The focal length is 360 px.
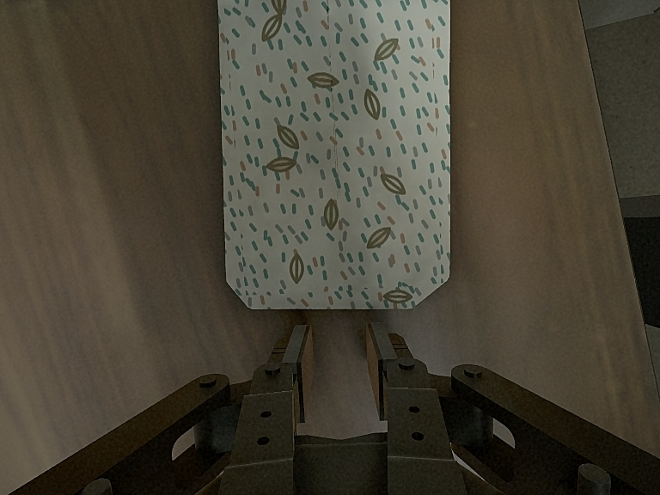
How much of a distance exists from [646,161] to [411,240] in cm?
122.2

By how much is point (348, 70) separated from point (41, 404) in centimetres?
19.6

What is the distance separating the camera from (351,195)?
143 mm

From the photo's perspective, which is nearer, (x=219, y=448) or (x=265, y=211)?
(x=219, y=448)

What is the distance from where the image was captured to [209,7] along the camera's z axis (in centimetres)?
15.1

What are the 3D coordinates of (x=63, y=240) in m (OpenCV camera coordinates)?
(-0.117, -0.003, 0.159)

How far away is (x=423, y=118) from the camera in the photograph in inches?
5.63

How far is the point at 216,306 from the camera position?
160 mm

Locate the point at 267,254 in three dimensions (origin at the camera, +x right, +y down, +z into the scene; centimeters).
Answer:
(-2.5, 0.3, 14.6)

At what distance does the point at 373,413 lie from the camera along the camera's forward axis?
16.2 cm

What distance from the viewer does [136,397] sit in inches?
6.42

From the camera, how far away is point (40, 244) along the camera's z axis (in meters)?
0.159

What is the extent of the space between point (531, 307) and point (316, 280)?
0.309 ft

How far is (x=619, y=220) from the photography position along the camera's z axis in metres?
0.155

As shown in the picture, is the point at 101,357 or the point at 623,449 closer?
the point at 623,449

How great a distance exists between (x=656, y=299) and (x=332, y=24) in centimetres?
51.3

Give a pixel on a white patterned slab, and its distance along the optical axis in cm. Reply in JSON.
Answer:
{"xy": [363, 170], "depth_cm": 14.2}

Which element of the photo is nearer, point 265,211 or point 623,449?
point 623,449
